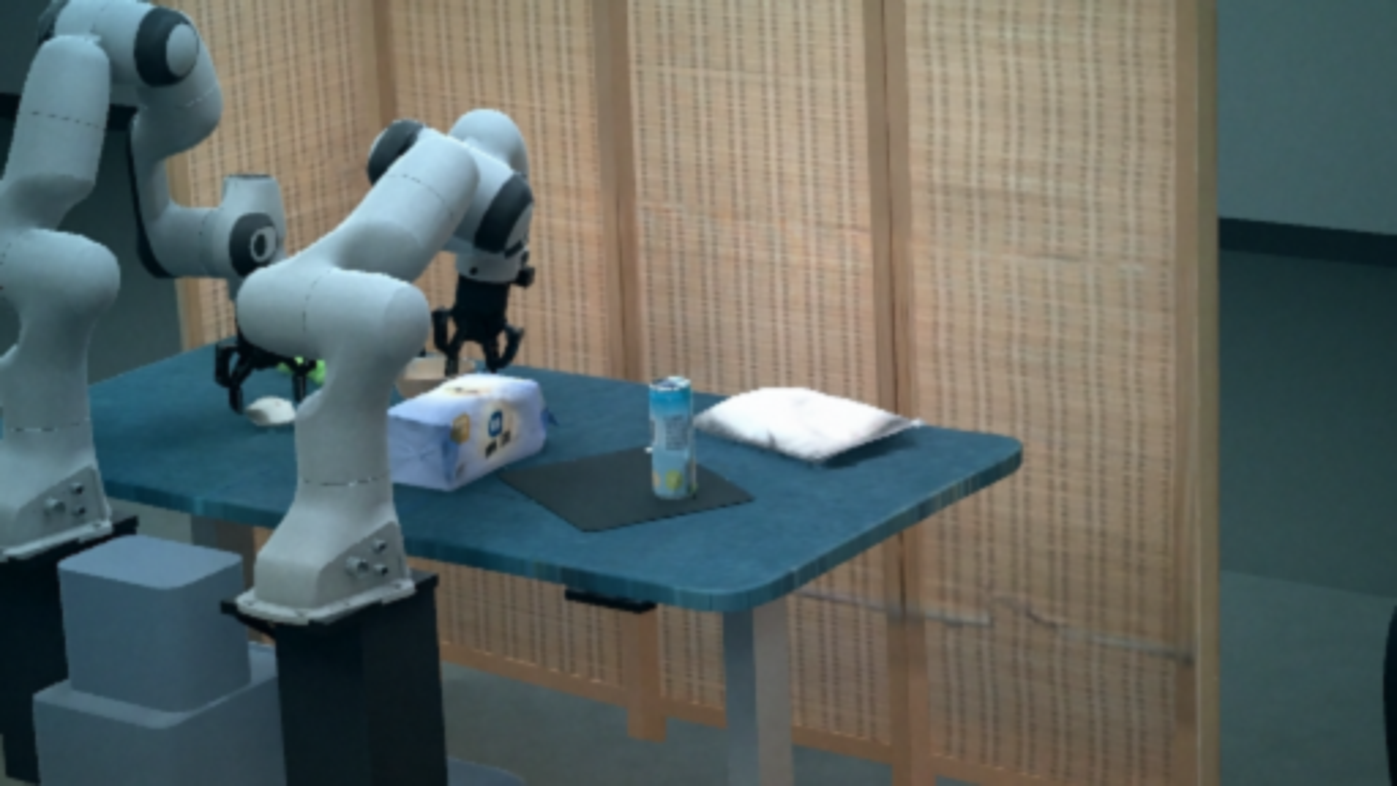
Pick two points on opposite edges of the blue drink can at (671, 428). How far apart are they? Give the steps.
True span: about 15.8 cm
Edges: (669, 376), (675, 499)
Span in pixels = sqrt((675 - 669)^2 + (499 - 376)^2) = 123 px
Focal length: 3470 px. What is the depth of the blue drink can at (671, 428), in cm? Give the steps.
Depth = focal length * true span / span in pixels = 3470 * 15.8 / 123 = 445.7 cm
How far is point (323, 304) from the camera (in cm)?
404.8
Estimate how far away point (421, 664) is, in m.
4.215
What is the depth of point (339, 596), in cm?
409.6
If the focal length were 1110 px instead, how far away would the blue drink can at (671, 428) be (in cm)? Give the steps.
Depth = focal length * true span / span in pixels = 1110 * 15.8 / 123 = 142.6 cm
